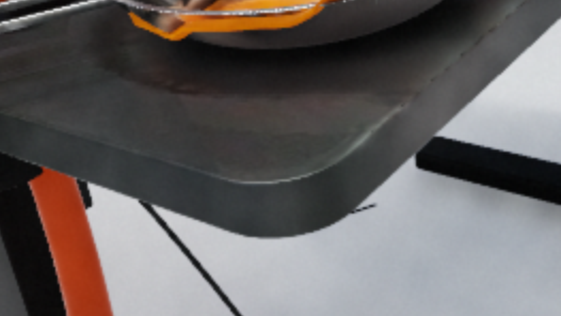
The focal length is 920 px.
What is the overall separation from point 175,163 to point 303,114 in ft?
0.119

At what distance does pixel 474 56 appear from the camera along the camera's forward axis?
0.851 feet

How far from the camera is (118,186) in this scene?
24.5 cm

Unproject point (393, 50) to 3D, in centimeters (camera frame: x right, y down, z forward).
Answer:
(3.1, -3.0, 26.3)

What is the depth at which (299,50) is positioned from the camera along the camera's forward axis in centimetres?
27.3

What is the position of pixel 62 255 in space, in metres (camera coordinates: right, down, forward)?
(-0.091, 0.041, 0.384)

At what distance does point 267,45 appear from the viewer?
0.875ft

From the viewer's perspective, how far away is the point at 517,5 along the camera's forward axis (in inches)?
10.93

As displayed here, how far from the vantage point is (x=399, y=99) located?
238 mm

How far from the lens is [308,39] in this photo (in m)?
0.262

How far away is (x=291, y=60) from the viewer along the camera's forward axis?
0.267 m

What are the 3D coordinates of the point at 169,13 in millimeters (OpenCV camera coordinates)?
(-31, -41, 258)

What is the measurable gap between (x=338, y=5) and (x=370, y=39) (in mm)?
30

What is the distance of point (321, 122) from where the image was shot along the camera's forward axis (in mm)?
233
